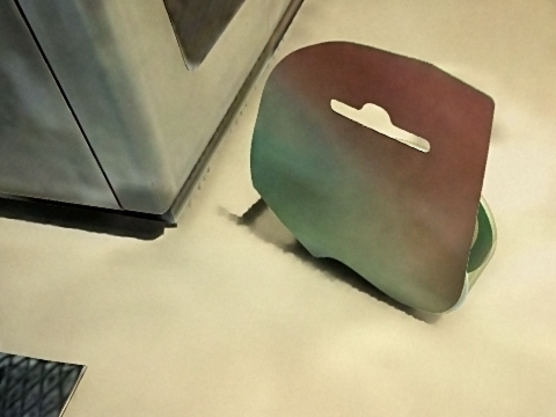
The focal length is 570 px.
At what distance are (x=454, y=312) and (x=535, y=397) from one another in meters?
0.041

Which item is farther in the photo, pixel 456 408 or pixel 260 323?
pixel 260 323

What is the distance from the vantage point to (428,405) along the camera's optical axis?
0.631 ft

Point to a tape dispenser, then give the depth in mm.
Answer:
(337, 166), 190 mm

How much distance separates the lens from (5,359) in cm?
23.0

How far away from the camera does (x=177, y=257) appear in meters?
0.255

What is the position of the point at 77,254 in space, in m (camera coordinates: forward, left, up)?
(0.266, 0.092, -0.021)

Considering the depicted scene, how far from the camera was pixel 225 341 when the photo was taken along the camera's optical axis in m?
0.222

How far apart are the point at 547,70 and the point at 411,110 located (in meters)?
0.193

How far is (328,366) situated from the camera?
0.683ft

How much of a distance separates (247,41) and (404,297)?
0.154m

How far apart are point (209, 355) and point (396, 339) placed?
71 mm

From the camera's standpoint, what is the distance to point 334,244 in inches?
8.83

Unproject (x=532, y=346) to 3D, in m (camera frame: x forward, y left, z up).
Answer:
(0.201, -0.091, -0.049)

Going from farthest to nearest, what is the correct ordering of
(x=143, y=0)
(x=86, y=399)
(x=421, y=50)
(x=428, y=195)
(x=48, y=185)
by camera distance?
(x=421, y=50)
(x=48, y=185)
(x=86, y=399)
(x=143, y=0)
(x=428, y=195)

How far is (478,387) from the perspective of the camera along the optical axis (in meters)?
0.194

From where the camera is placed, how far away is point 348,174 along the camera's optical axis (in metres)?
0.189

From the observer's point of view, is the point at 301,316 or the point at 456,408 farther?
the point at 301,316
